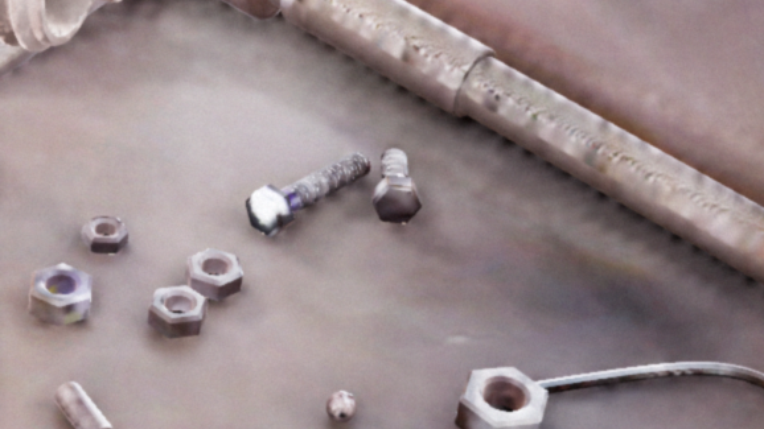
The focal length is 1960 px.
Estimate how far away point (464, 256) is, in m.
0.395
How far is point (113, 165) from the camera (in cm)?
40.1
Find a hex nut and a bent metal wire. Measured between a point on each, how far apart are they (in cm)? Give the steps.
Hex nut: at (509, 387), depth ≈ 35.6 cm
Bent metal wire: at (752, 379), depth ≈ 37.5 cm
Offset across the image ≈ 4.7 cm
Depth offset = 37.5 − 35.6 = 1.9 cm
Straight-line distance = √(offset across the image² + depth offset²) = √(4.7² + 1.9²) = 5.1 cm
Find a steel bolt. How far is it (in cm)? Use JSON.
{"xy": [402, 203], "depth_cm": 39.7}
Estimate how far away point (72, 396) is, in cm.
33.8
